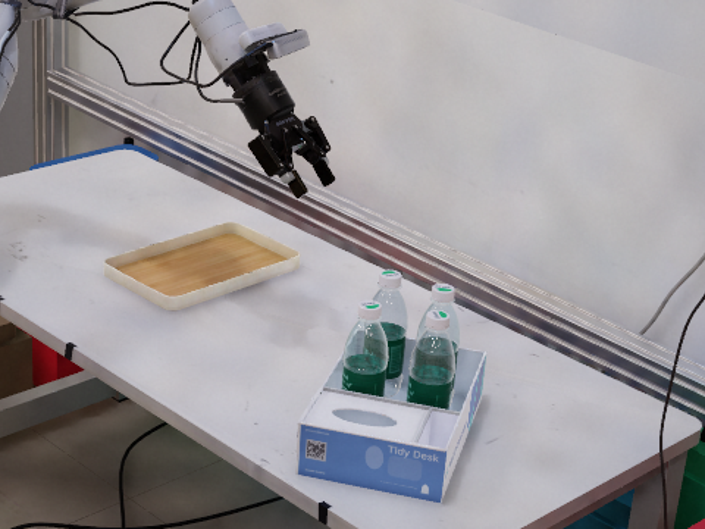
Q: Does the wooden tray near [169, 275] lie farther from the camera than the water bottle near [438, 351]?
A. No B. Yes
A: B
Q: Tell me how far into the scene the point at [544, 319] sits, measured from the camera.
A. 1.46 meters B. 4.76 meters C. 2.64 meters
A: C
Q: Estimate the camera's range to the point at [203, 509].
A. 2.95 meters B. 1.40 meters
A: A
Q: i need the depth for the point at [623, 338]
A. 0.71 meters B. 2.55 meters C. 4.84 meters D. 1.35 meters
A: B
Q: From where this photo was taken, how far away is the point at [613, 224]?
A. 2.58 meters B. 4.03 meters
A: A
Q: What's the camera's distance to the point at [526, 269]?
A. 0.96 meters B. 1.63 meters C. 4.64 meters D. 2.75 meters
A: D
